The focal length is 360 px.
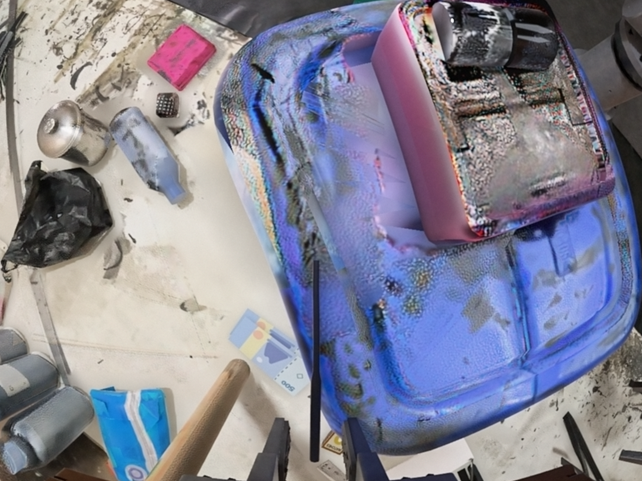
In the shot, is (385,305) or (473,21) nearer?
(473,21)

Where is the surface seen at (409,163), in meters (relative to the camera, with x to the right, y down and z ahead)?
(0.040, -0.035, 0.157)

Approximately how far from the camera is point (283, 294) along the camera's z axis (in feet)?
0.568

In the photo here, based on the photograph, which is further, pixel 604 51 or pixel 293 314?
pixel 604 51

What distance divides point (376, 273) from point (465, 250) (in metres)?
0.045

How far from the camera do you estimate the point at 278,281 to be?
17.2cm

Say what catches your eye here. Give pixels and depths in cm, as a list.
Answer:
- thin black rod (313, 432): 15.6 cm
- grey bottle (8, 385): 37.0 cm
- black plastic bag (50, 198): 43.5 cm
- steel ruler (10, 82): 49.5 cm

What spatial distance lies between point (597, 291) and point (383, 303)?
0.131 meters

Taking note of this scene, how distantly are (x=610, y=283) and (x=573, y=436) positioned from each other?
607 mm

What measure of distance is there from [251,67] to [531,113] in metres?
0.129

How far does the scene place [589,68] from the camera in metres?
0.405

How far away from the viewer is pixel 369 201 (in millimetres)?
162

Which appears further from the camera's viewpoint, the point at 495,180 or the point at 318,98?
the point at 318,98

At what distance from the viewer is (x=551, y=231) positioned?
0.537 ft

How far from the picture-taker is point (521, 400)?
16.1 cm

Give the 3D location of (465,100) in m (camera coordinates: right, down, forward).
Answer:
(0.055, -0.053, 0.123)

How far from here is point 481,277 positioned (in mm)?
163

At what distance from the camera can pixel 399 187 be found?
162 millimetres
